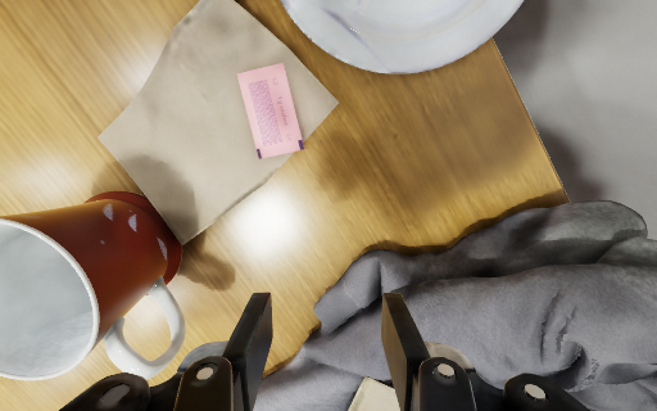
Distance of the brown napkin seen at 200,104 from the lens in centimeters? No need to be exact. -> 21 centimeters.
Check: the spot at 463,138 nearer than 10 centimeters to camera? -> Nope.
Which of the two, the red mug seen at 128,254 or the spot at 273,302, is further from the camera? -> The spot at 273,302.
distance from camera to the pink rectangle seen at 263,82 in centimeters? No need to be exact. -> 20 centimeters.
